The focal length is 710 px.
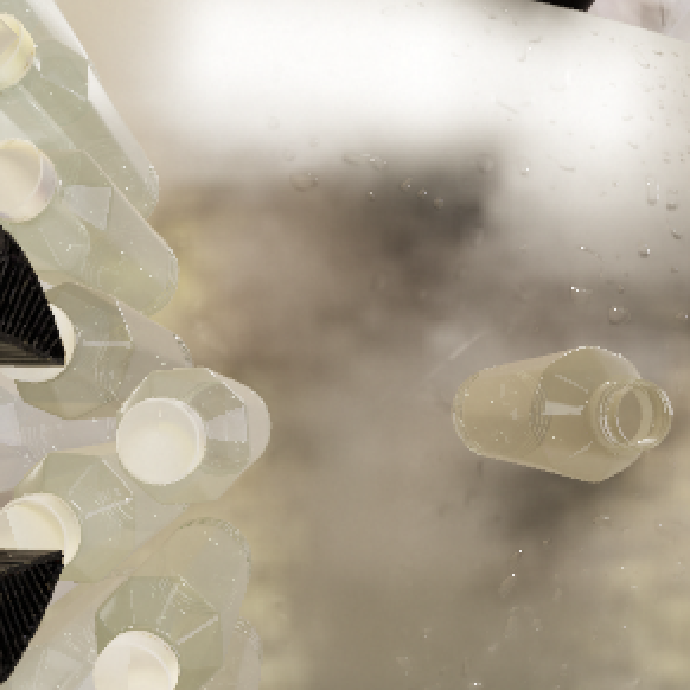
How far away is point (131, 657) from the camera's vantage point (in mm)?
220

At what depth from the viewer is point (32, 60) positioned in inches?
9.89

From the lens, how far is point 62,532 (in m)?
0.222

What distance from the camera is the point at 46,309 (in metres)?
0.174

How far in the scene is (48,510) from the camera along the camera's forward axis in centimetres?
22.3

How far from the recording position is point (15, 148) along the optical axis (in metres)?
0.234

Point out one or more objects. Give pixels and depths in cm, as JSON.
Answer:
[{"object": "uncapped clear bottle", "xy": [584, 409], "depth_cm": 26.6}]

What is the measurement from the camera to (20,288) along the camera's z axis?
6.25 inches
